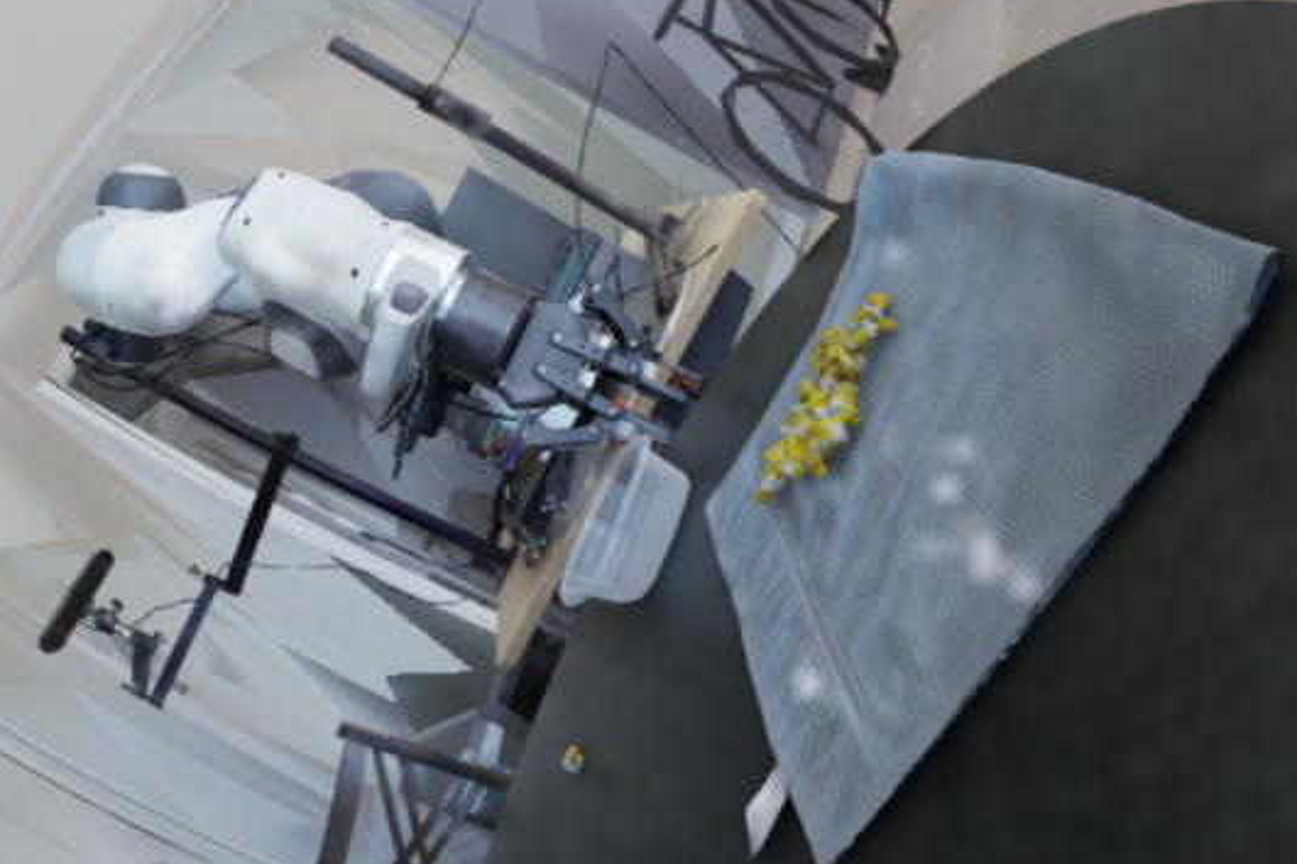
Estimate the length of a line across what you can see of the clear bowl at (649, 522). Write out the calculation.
Actual size ≈ 14.0 cm
Edges: (599, 599), (658, 457)
Size in the image = √((658 − 599)² + (599 − 457)²) = 154 px
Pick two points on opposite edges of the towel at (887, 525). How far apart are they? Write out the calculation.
Actual size ≈ 33.4 cm
Edges: (766, 728), (1092, 183)
Size in the image = √((1092 − 766)² + (728 − 183)²) = 635 px
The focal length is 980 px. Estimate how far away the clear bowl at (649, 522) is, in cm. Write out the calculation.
Depth = focal length × actual size ÷ size in the image = 980 × 14.0 ÷ 154 = 89.1 cm
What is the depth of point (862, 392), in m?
0.622
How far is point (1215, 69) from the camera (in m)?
0.419
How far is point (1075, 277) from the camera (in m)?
0.448
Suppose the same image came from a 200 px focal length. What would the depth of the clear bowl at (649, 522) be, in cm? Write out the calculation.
Depth = focal length × actual size ÷ size in the image = 200 × 14.0 ÷ 154 = 18.2 cm
